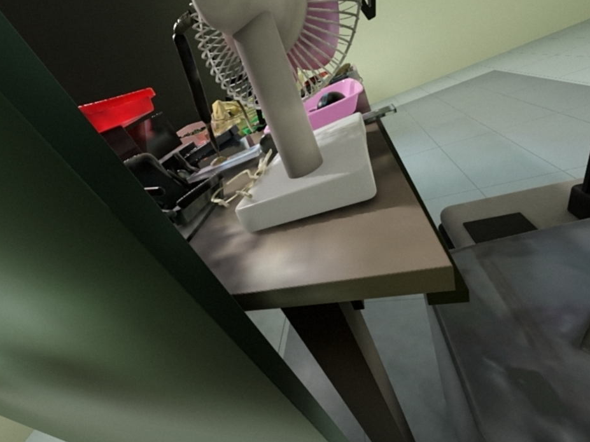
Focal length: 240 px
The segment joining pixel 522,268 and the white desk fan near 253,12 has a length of 42.4 cm.
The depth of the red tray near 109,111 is 39.2 cm.
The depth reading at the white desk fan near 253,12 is 19.6 cm.
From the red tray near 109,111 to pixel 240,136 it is 22.8 cm.
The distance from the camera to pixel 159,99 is 94.7 cm.
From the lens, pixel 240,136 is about 50.8 cm away.
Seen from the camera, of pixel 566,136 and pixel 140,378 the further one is pixel 566,136.
